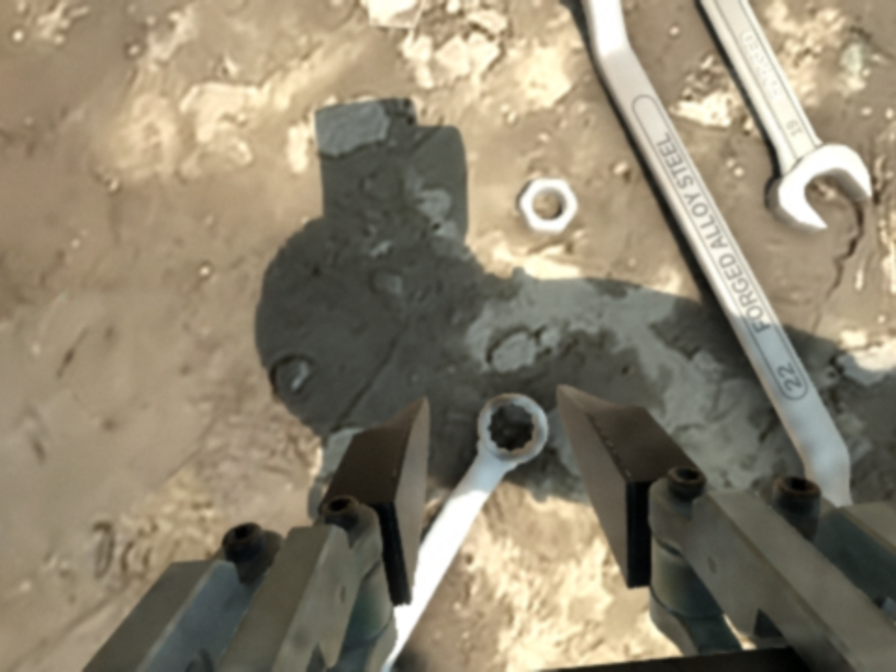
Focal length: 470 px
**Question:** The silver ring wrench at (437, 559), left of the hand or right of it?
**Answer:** Left, that's it.

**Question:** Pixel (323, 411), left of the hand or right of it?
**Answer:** Left, that's it.

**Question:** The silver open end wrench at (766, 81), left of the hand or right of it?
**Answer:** Right, that's it.

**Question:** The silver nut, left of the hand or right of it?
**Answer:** Right, that's it.

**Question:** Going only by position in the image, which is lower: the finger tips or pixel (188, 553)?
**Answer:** Pixel (188, 553) is lower in the image.

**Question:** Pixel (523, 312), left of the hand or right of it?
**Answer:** Right, that's it.

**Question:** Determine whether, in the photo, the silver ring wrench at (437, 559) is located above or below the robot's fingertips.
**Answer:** In the photo, the silver ring wrench at (437, 559) is below the robot's fingertips.

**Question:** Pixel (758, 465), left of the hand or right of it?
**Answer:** Right, that's it.

